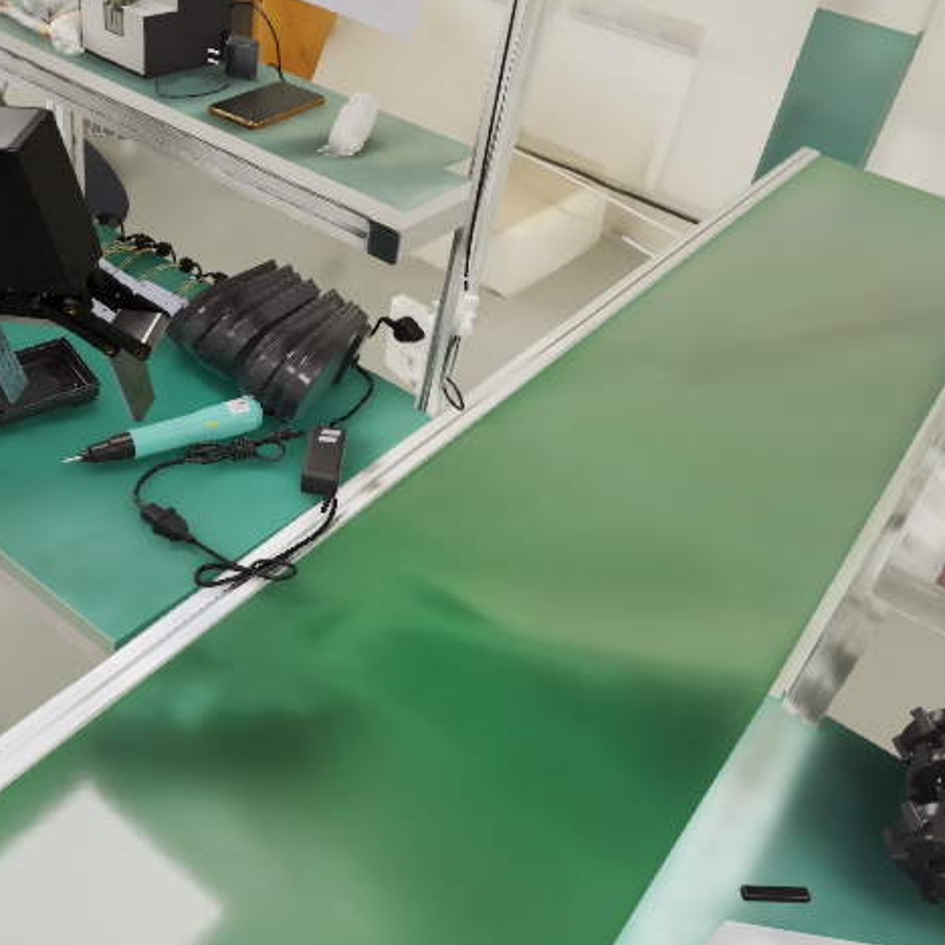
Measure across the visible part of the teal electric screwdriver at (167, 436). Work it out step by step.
Physical size ≈ 23.0 cm
Endpoints: (82, 462), (262, 409)
Size in the image = √((262 - 82)² + (462 - 409)²) = 188 px
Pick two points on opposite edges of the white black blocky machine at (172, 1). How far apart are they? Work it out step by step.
Physical size ≈ 19.3 cm
Endpoints: (79, 1), (232, 1)
Size in the image = 232 - 79 = 153 px
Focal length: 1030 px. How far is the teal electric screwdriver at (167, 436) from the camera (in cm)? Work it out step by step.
Depth = focal length · physical size / size in the image = 1030 · 23.0 / 188 = 126.0 cm
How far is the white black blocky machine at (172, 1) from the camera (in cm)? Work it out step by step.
Depth = focal length · physical size / size in the image = 1030 · 19.3 / 153 = 129.9 cm
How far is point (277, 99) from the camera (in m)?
1.285
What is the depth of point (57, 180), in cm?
54.7
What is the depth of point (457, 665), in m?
1.076
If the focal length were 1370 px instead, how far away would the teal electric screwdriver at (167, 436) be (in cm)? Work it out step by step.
Depth = focal length · physical size / size in the image = 1370 · 23.0 / 188 = 167.6 cm
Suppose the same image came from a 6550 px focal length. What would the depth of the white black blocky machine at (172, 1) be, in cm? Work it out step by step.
Depth = focal length · physical size / size in the image = 6550 · 19.3 / 153 = 826.2 cm
